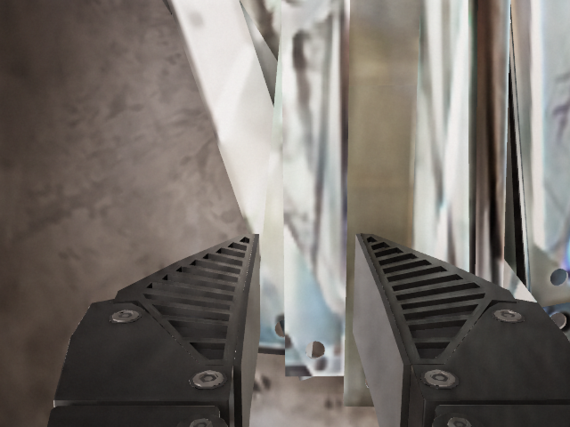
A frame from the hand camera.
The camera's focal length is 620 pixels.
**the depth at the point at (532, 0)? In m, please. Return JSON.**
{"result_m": 0.180}

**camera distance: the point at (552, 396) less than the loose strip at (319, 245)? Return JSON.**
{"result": true}

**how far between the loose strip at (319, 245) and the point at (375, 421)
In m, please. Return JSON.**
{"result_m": 0.069}

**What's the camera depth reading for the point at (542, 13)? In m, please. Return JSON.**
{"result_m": 0.181}

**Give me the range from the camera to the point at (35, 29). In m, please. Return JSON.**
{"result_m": 0.204}

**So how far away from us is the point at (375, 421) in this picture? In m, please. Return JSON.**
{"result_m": 0.209}

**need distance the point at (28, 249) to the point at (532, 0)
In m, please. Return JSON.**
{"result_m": 0.169}

